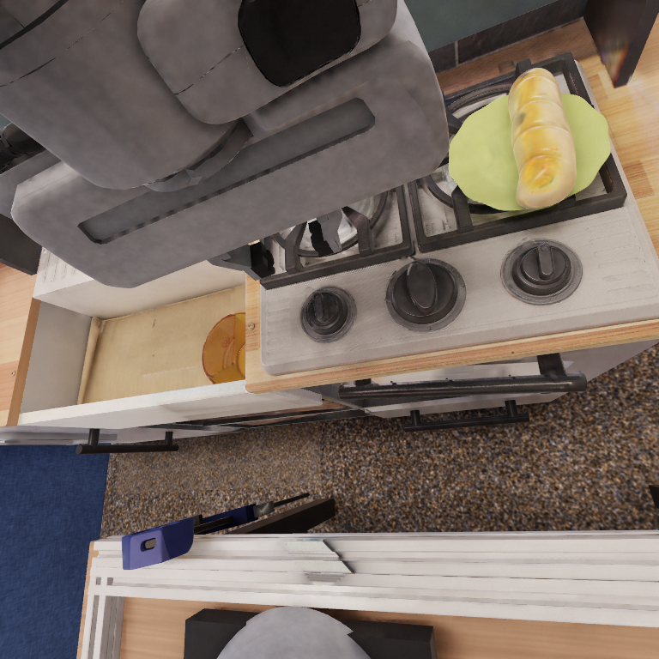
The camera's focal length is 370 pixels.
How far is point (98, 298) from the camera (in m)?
0.49
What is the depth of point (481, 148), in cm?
27.1
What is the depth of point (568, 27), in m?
0.31
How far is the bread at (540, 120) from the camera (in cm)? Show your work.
Actual size ≈ 9.0 cm
Endpoints: (536, 67), (548, 205)
Size in pixels = √((548 - 536)² + (205 - 67)²) = 139 px
Depth = focal length × actual size / size in pixels = 370 × 9.0 / 139 = 24.0 cm
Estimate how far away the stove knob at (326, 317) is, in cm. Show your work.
Actual size ≈ 3.6 cm
Endpoints: (326, 291), (326, 335)
Size in pixels = 335 - 291 = 44 px
Depth = focal length × actual size / size in pixels = 370 × 3.6 / 44 = 30.3 cm
